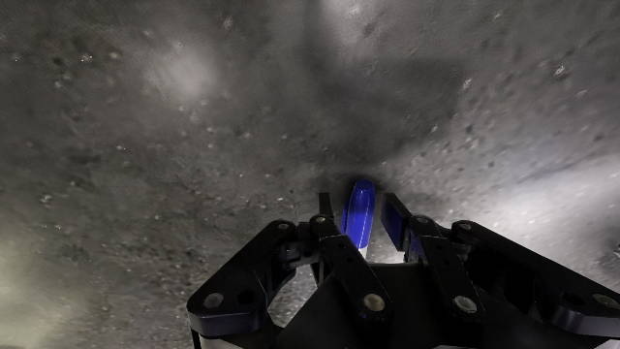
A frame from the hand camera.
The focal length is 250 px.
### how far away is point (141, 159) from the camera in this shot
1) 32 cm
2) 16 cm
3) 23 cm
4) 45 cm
2

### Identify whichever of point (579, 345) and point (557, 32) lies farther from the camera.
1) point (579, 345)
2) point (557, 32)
2

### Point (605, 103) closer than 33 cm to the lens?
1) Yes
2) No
1

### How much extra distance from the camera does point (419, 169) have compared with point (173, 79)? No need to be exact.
3 cm

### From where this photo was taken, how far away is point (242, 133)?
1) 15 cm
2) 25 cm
1

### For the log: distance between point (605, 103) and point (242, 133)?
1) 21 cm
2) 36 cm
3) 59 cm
1

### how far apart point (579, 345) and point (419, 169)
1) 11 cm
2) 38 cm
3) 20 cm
1

